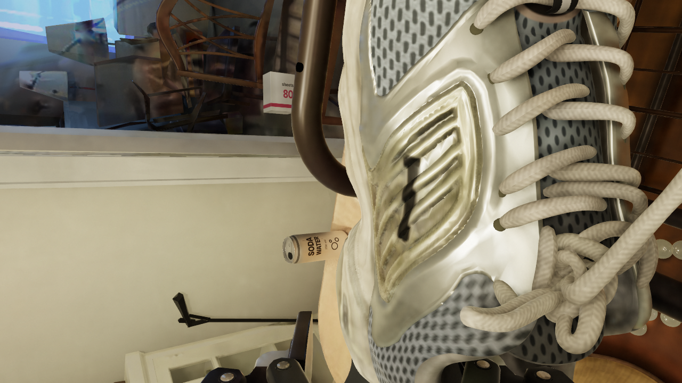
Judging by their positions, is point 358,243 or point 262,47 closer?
point 358,243

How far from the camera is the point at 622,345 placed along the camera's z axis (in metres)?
0.470

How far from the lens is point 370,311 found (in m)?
0.193

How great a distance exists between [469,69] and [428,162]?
0.032m

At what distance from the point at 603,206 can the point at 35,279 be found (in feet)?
6.158

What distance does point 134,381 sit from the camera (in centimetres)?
178.0

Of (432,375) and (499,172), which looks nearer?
(499,172)

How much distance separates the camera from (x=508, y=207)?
129mm

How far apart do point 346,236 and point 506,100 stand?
77.7 centimetres

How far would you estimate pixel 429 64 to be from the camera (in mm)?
140

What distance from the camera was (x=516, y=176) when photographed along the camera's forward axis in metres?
0.125

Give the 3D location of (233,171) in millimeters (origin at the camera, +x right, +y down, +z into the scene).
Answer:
(-428, -82, 1696)

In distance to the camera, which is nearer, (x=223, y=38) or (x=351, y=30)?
(x=351, y=30)

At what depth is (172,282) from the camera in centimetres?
185.5

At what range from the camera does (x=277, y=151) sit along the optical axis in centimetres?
183.5

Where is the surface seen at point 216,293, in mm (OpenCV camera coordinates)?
(-588, 485, 2011)

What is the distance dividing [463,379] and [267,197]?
178.6cm
